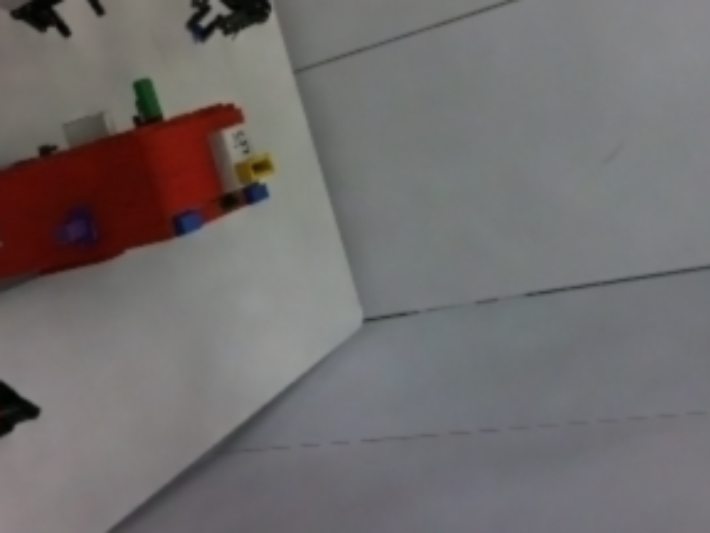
* **the soda machine cabinet at pixel (13,255) camera distance:** 0.817 m
* **depth to the spot at pixel (161,77):** 1.131 m
* **spatial distance the soda machine cabinet at pixel (13,255) to the spot at pixel (77,304):** 0.145 m
* **closest between the spot at pixel (306,282) and the spot at pixel (195,366):** The spot at pixel (195,366)
* **depth of the spot at pixel (77,304):** 0.953 m
* **the spot at pixel (294,43) depth:** 1.425 m
* **the spot at pixel (294,43) to the spot at pixel (195,366) straight line:** 0.564 m
* **depth reading for the spot at pixel (134,62):** 1.089 m
